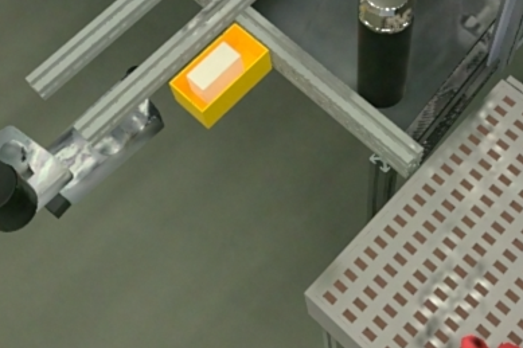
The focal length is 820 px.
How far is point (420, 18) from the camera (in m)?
1.190
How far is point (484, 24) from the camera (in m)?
1.176
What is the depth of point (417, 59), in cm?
115.8
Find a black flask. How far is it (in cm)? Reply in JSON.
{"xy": [386, 89], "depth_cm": 107.3}
